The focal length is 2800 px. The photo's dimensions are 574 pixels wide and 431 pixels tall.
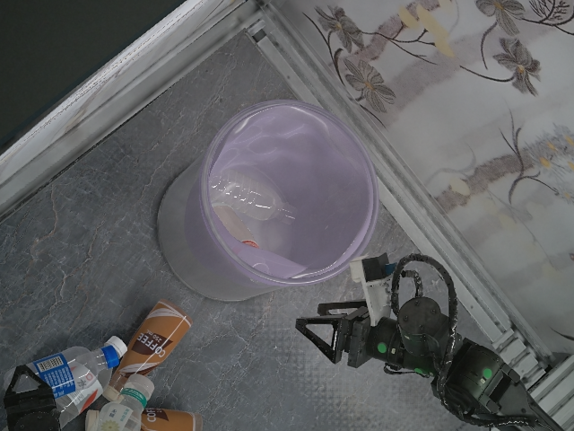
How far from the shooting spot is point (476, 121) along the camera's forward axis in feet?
13.335

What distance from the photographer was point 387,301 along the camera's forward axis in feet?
12.351

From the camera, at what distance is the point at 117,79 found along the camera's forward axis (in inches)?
158.67

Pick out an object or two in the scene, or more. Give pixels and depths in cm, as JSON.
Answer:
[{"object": "purple container", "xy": [329, 233], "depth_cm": 395.4}, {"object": "brown coffee bottle", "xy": [151, 349], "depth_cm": 401.2}, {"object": "clear plastic bottle", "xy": [221, 184], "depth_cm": 409.6}]

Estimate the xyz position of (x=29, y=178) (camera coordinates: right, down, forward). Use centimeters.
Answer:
(-37.6, -5.4, 407.9)

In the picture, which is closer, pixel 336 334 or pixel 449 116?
pixel 336 334

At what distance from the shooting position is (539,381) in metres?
4.303

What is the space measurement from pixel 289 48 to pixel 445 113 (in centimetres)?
28.9

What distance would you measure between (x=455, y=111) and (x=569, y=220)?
0.760ft

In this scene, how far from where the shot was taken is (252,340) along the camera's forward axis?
413.0 centimetres

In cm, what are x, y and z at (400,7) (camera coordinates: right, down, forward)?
(16.3, -29.8, 401.6)

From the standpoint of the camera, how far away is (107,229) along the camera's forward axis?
160.88 inches

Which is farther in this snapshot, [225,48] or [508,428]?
[225,48]

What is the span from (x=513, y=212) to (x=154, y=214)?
0.534 metres

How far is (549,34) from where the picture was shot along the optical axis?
3.757m

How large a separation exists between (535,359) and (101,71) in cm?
135.2

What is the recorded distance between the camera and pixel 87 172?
13.428ft
